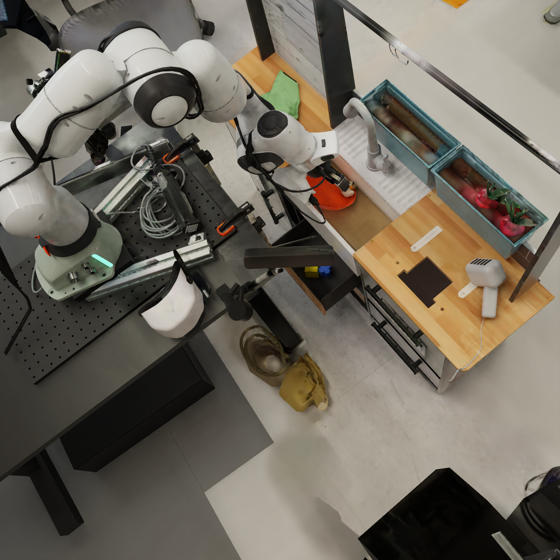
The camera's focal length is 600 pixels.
line length the spot at pixel (376, 292) to the headset at (166, 311) (feet): 2
the headset at (166, 311) distance from lens (feet): 4
depth at the radish at (508, 227) (feet): 4
the spot at pixel (286, 555) distance to camera (feet): 6
depth at the spot at pixel (496, 418) (feet): 6
direct distance the white handheld gadget at (489, 277)–the spot at pixel (424, 92) (feet): 4
nearer to lens (the white handheld gadget at (489, 277) / the spot at pixel (235, 353)): white handheld gadget at (489, 277)
